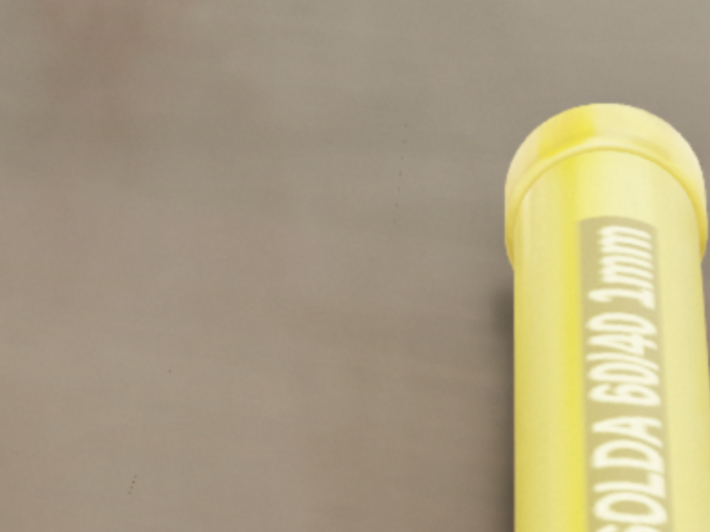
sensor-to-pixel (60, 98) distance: 21 inches
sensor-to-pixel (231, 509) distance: 18 inches
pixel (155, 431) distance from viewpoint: 18 inches
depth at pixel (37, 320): 19 inches
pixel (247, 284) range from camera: 19 inches
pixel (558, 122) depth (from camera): 19 inches
